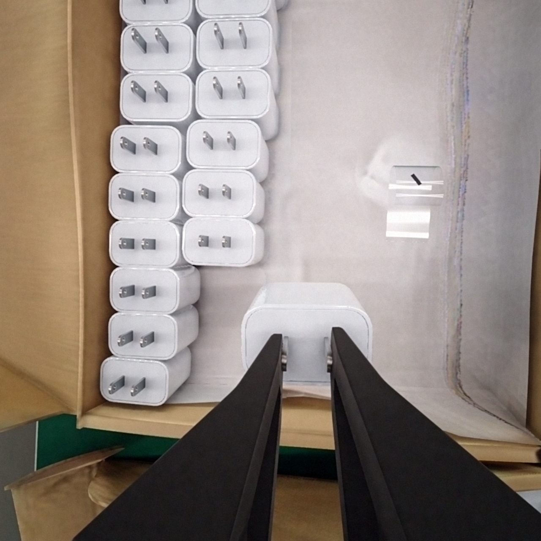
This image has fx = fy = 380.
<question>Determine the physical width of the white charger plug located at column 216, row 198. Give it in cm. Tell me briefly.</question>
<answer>The white charger plug located at column 216, row 198 measures 2.7 cm across.</answer>
